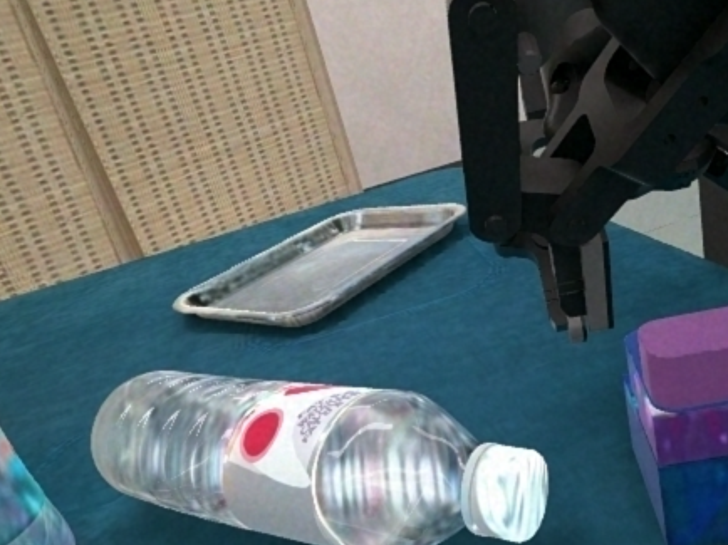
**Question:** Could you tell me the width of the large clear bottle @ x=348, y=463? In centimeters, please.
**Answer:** 6.1 centimeters

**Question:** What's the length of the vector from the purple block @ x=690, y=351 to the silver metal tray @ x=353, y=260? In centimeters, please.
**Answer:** 46.5 centimeters

